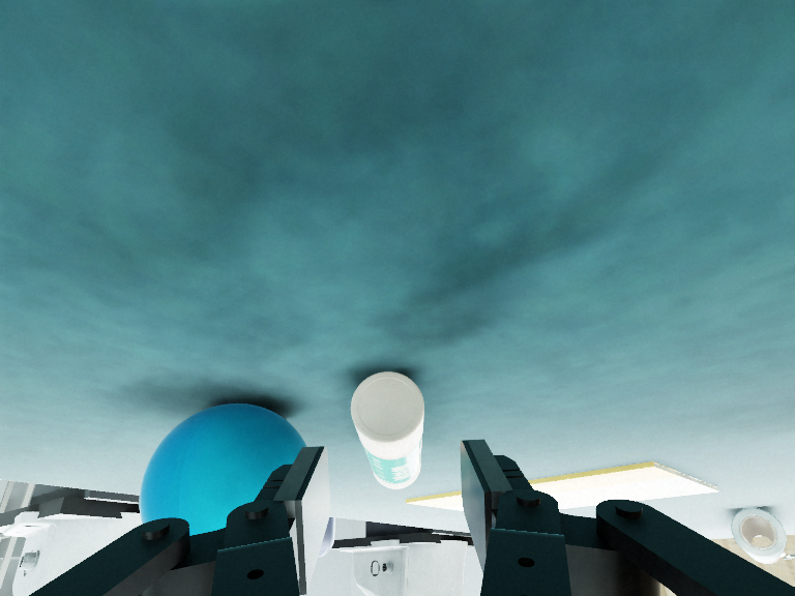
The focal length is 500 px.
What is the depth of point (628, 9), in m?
0.07
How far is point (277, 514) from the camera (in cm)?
10.4
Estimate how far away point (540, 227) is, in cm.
10.8
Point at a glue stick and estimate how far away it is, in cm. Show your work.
Position in the image: (403, 468)
Opposite edges: (372, 470), (421, 460)
Size in the image = √((421 - 372)² + (470 - 460)²) = 50 px
Physical size ≈ 2.2 cm
Distance from the camera = focal length · physical size / size in the image = 500 · 2.2 / 50 = 22.0 cm
